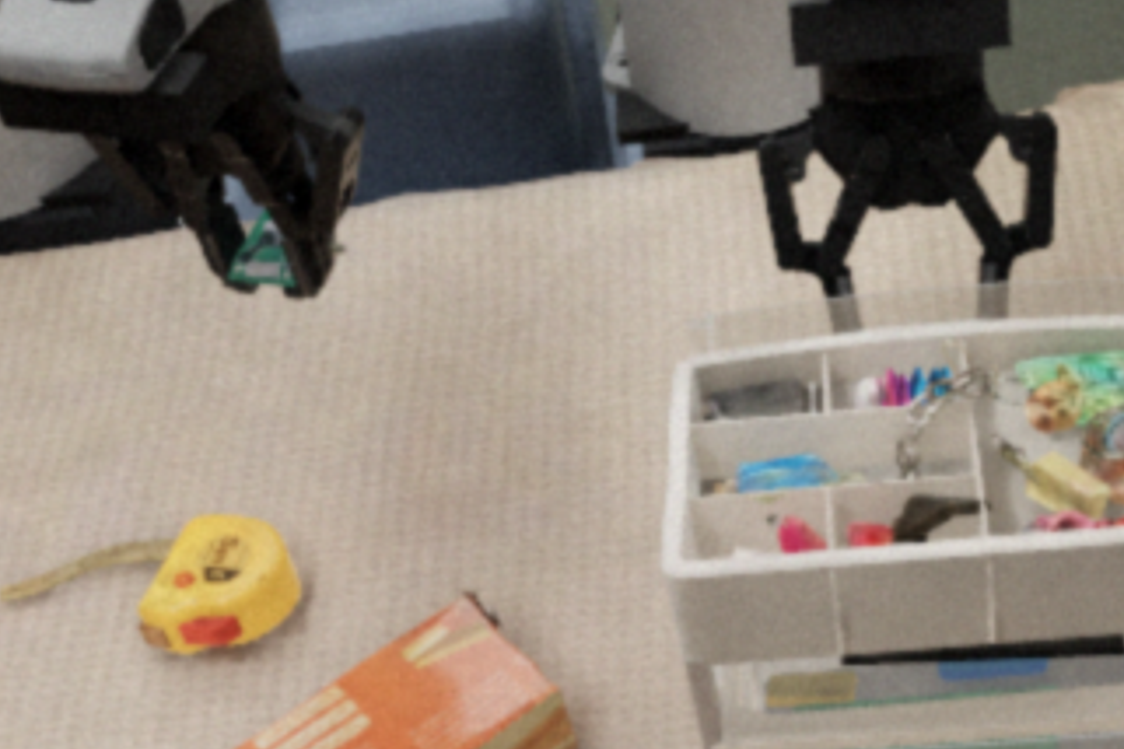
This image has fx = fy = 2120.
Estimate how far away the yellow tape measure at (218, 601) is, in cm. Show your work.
Physical size: about 8.0 cm
Opposite edges: (188, 653), (266, 521)
Size in the image = sqrt((266 - 188)^2 + (653 - 521)^2) = 153 px
Distance = focal length * physical size / size in the image = 2120 * 8.0 / 153 = 110.8 cm
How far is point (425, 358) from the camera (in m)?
1.243
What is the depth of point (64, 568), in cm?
115.7
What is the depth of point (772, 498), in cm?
83.8
